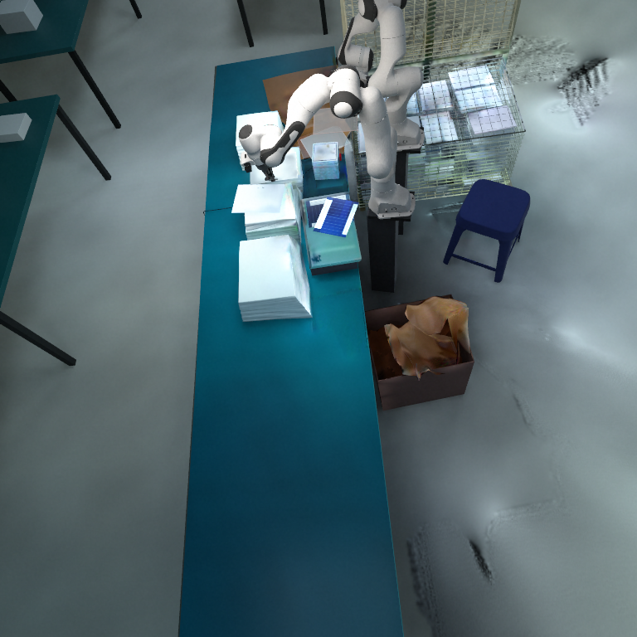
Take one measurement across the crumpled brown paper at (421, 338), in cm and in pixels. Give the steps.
Real size ≈ 38.8 cm
Edges: (391, 351), (467, 319)
Size in the image = sqrt((467 - 391)^2 + (351 - 319)^2) = 82 px
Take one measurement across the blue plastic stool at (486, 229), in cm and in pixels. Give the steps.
Real size ≈ 47.2 cm
Edges: (475, 264), (502, 184)
Size in the image = sqrt((502 - 475)^2 + (264 - 184)^2) = 84 px
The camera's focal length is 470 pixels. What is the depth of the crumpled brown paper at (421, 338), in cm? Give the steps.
Depth = focal length * real size / size in the image = 470 * 38.8 / 82 = 222.4 cm
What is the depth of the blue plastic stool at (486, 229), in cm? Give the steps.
Depth = focal length * real size / size in the image = 470 * 47.2 / 84 = 264.1 cm
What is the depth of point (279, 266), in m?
2.105
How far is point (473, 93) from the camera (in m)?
2.851
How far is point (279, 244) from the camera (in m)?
2.161
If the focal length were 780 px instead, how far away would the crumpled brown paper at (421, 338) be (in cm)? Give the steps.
Depth = focal length * real size / size in the image = 780 * 38.8 / 82 = 369.1 cm
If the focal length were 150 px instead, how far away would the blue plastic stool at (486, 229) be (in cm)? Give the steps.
Depth = focal length * real size / size in the image = 150 * 47.2 / 84 = 84.3 cm
